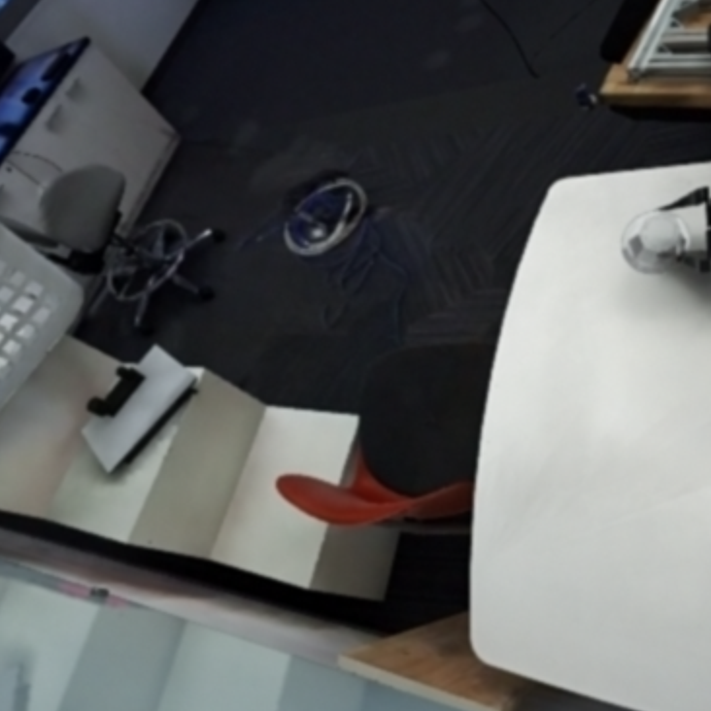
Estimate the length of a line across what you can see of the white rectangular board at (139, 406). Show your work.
True size ≈ 29.6 cm
Edge pixels: (95, 454), (180, 363)
Size in the image = √((180 - 95)² + (454 - 363)²) = 125 px
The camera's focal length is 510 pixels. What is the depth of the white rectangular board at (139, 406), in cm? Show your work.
Depth = focal length × true size / size in the image = 510 × 29.6 / 125 = 120.8 cm
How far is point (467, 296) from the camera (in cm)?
193.3
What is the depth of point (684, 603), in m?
0.66
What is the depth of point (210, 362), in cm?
229.2
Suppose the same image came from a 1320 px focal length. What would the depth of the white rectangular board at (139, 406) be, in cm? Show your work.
Depth = focal length × true size / size in the image = 1320 × 29.6 / 125 = 312.6 cm
